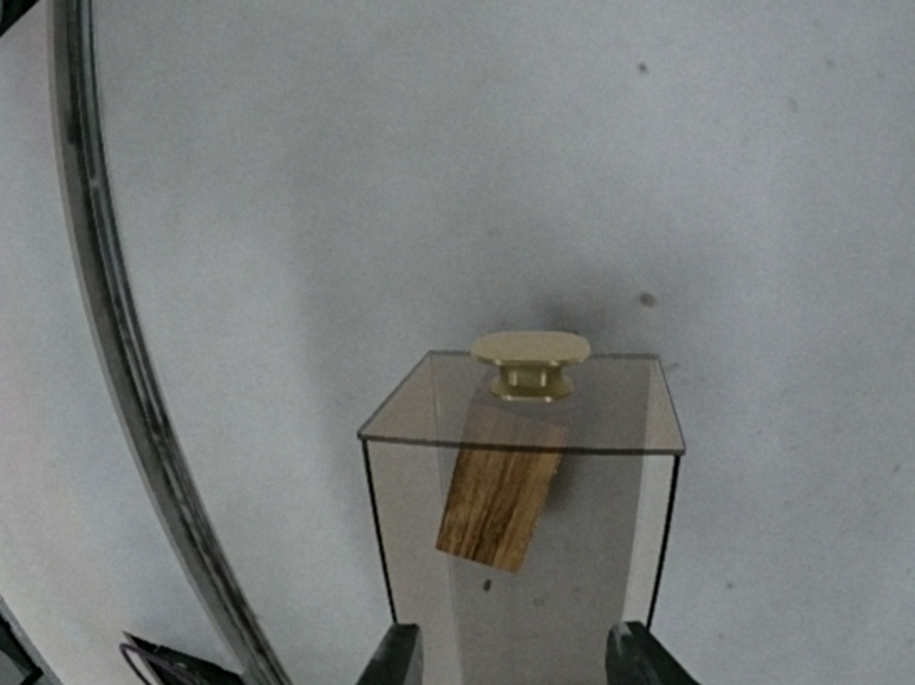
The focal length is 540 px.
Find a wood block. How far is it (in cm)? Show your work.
Pixel: (510, 496)
Endpoints: (449, 488), (539, 514)
Apparent size = sqrt((539 - 449)**2 + (514 - 488)**2) = 94 px
Actual size ~ 2.9 cm
Distance = focal length * actual size / apparent size = 540 * 2.9 / 94 = 16.7 cm
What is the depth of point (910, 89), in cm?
12.3
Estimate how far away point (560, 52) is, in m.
0.149
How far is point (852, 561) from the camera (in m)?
0.167
